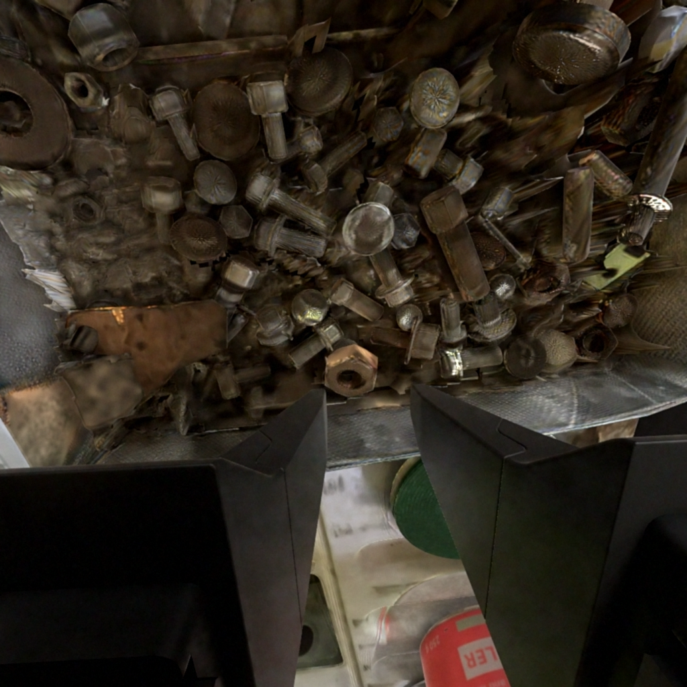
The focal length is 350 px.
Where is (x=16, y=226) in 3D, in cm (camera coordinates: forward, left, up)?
(11.4, 10.6, 3.8)

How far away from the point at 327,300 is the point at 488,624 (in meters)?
0.10

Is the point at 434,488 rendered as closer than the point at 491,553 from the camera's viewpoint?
No

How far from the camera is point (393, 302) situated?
0.13m

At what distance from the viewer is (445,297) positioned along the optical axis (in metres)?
0.13

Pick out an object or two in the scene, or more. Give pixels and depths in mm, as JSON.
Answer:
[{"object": "flat orange-brown scrap", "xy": [170, 329], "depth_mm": 132}, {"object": "large nut", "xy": [338, 359], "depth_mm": 132}]

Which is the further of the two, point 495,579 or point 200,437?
point 200,437

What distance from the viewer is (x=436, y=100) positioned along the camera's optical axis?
0.10 m

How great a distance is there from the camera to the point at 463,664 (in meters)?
0.23

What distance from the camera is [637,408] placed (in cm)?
12.3

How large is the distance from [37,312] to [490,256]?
0.17 metres

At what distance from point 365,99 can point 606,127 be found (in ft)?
0.24

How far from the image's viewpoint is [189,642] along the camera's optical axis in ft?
0.11

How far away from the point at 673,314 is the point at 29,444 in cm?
23.2

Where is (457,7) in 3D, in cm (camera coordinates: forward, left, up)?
(9.3, -3.0, 8.8)

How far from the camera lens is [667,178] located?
0.10 metres

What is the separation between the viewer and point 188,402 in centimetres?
14.5
